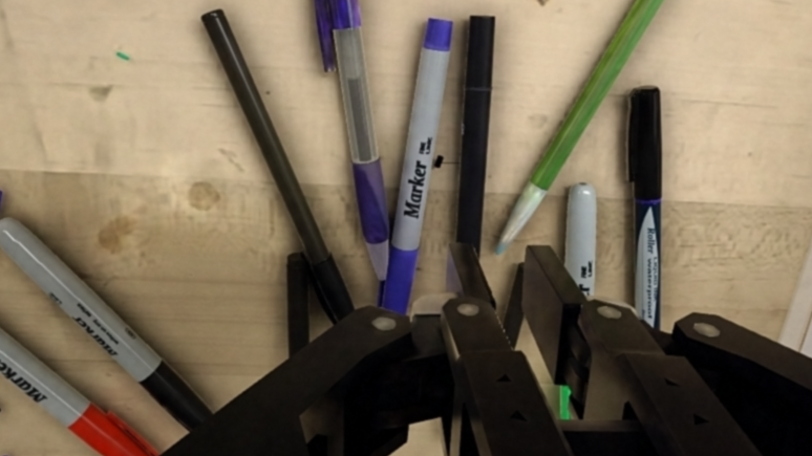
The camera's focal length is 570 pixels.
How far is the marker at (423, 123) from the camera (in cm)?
22.1
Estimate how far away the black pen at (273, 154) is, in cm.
21.7
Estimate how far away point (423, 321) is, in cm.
12.8
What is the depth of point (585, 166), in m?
0.234
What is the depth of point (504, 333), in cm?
11.3
